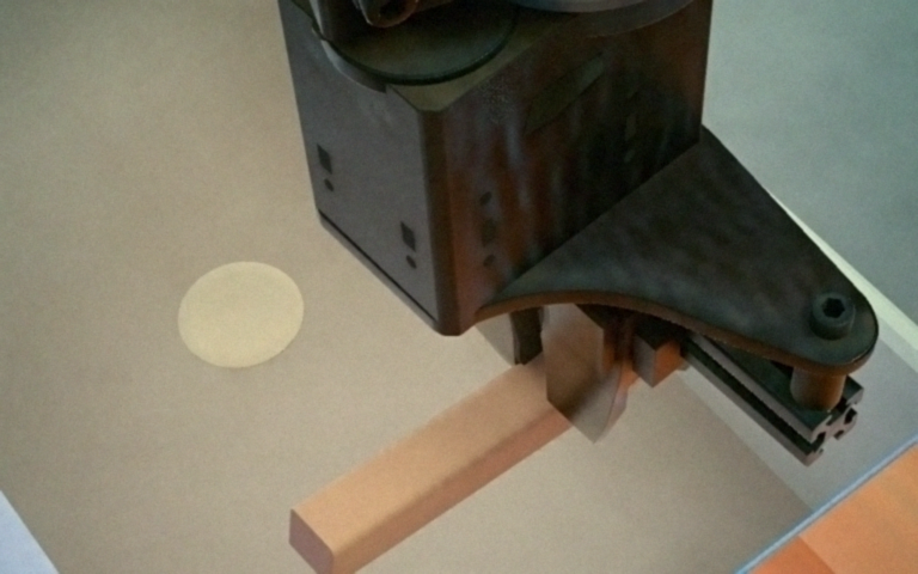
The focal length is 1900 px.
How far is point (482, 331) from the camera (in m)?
0.306
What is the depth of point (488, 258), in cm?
23.2
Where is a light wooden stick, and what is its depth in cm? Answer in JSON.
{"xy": [326, 538], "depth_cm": 27.8}
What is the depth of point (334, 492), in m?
0.284
